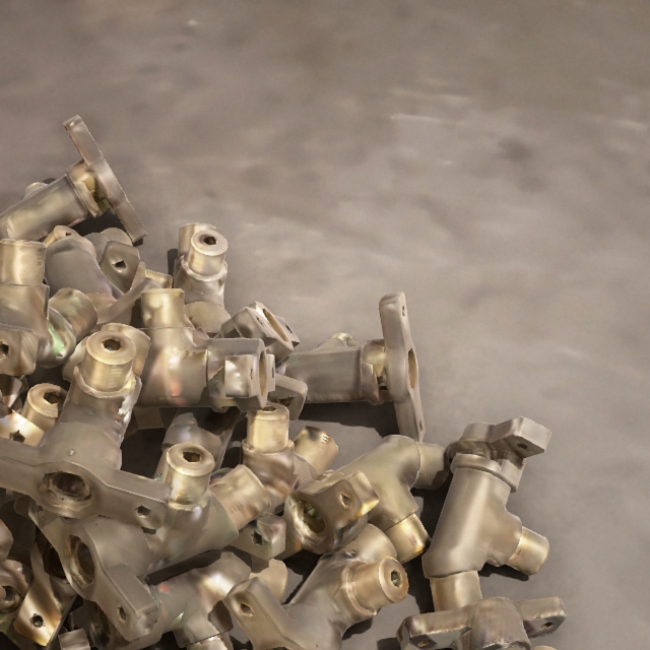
- estimated depth of the valve at (381, 373) (metres): 0.284
- camera-to-spot at pixel (159, 468) distance (metres): 0.250
- the spot at pixel (72, 581) or the spot at pixel (351, 214) nearer camera: spot at pixel (72, 581)
- camera depth of the spot at pixel (433, 600) (metres): 0.261
